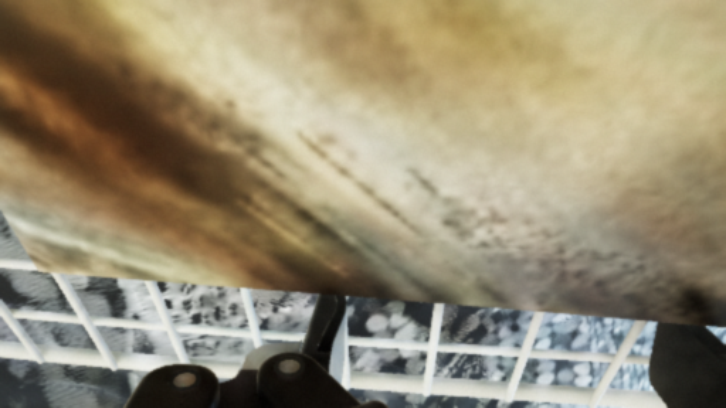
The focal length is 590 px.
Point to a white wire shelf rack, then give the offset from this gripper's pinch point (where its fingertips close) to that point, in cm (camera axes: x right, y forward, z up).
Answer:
[499, 387], offset (0.9, 2.7, -3.1)

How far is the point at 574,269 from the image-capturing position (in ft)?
0.393

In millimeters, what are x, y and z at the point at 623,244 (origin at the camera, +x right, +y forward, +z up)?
(50, 113, -8)

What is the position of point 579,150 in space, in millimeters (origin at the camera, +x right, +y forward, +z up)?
(36, 98, 9)

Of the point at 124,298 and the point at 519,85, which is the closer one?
the point at 519,85

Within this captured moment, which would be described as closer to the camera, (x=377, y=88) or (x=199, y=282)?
(x=377, y=88)

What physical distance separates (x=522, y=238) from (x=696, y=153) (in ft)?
0.110

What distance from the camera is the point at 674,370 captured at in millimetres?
142

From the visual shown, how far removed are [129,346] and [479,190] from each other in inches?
33.43

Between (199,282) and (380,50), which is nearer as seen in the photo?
(380,50)

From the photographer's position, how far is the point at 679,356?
14.0 cm

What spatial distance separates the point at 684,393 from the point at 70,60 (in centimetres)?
14.6

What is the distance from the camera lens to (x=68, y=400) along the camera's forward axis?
1.023m

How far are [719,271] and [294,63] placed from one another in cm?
9.2

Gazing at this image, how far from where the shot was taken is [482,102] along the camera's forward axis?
9.3 cm

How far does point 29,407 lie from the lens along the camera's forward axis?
104.7 cm

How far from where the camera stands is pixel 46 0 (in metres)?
0.087

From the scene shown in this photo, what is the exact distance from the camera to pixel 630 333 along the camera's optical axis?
16.1 cm
